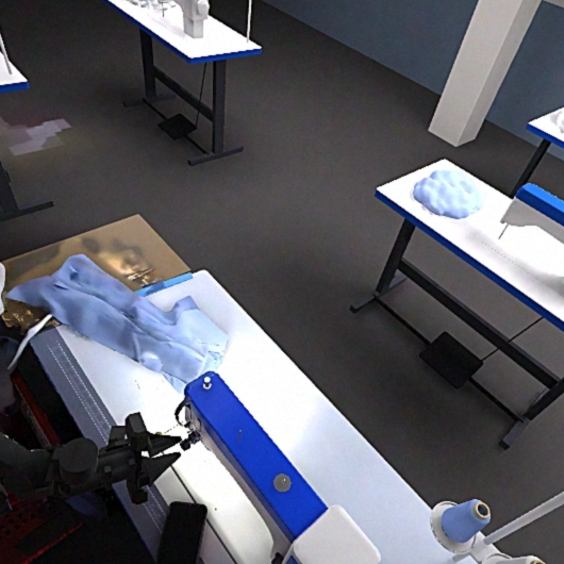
The estimated depth of the blue thread cone at pixel <454, 520> from the camera is 76 cm.
Relative to the camera, the mobile phone at pixel <177, 536> sits at a depth of 86 cm.
The segment joining the mobile phone at pixel <177, 536> and the blue thread cone at pixel <454, 520> has a length of 53 cm.
